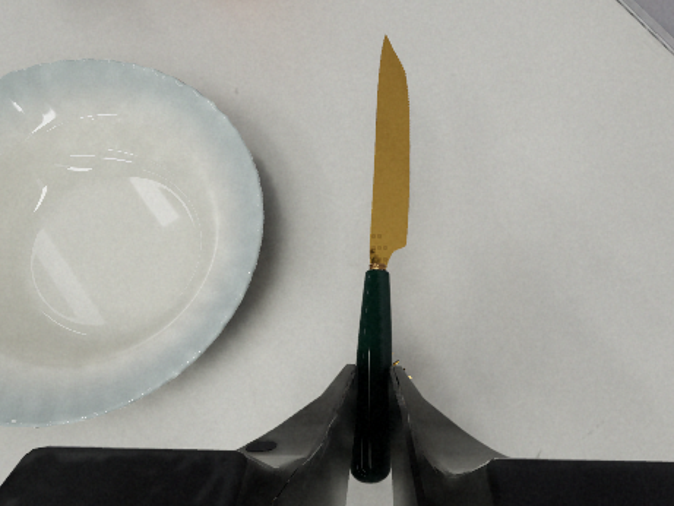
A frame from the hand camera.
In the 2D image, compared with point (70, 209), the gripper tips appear lower.
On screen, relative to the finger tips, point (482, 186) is higher.
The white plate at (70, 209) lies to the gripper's left.
